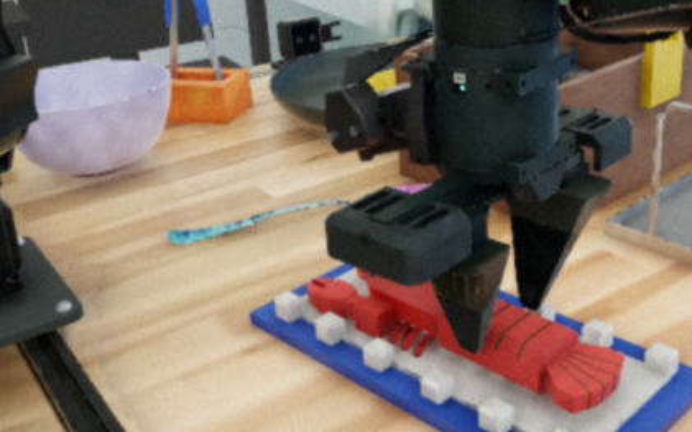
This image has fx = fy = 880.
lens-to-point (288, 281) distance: 580 millimetres
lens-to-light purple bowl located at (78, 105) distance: 833 millimetres
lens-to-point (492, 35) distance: 367 millimetres
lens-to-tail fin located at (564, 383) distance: 414 millimetres
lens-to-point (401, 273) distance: 354 millimetres
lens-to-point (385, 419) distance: 447 millimetres
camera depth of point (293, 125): 859 millimetres
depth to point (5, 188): 761 millimetres
